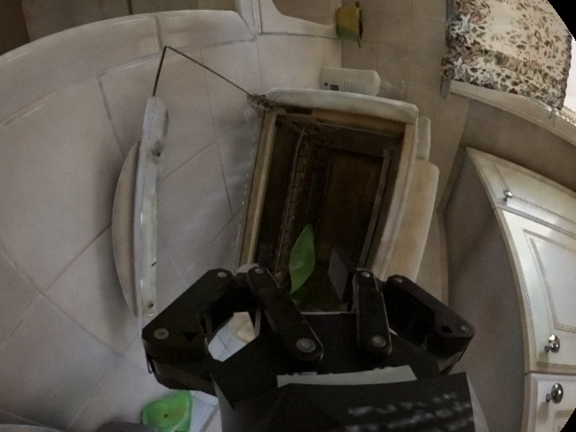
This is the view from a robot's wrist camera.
I'd like the distance from the camera to the yellow green container at 349,23.
A. 12.9 in B. 20.9 in
=> B
Quick one: the point at 128,183 or the green snack pack at 300,256, which is farther out from the camera?
A. the green snack pack at 300,256 B. the point at 128,183
=> A
Find which of the point at 286,370 and the point at 109,220 lies farther from the camera.
A. the point at 286,370 B. the point at 109,220
=> B
Between the yellow green container at 349,23 and the point at 316,238, what's the distance?
A. 44.1 in B. 155.6 in C. 82.8 in D. 23.5 in
=> D
